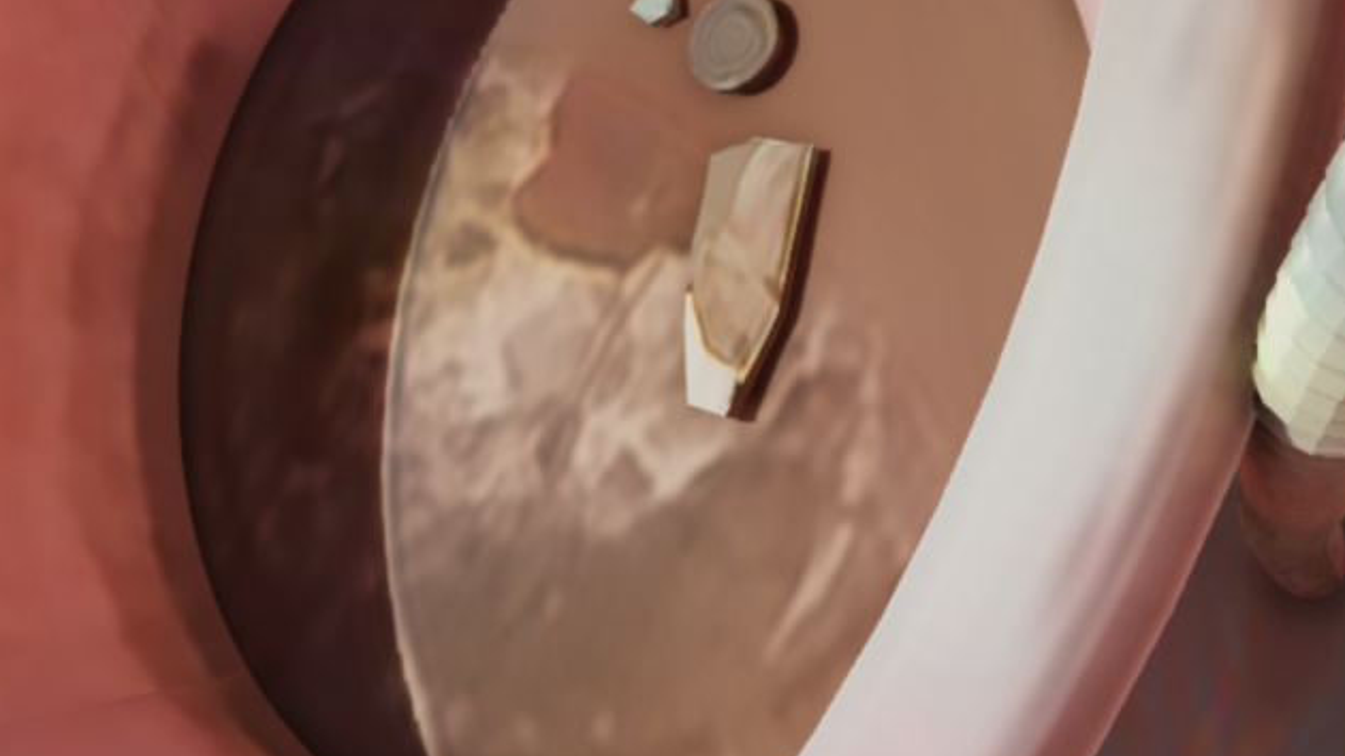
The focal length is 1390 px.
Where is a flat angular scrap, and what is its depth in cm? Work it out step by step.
Position in the image: (748, 268)
Endpoints: (712, 411), (767, 139)
Size in pixels = √((767 − 712)² + (411 − 139)²) = 278 px
Actual size ≈ 7.4 cm
Distance from the camera = focal length × actual size / size in pixels = 1390 × 7.4 / 278 = 37.0 cm
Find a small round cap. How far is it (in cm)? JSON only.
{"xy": [752, 45], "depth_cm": 37.4}
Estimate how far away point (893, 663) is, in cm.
14.0
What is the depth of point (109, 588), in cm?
45.2
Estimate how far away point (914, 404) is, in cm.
33.9
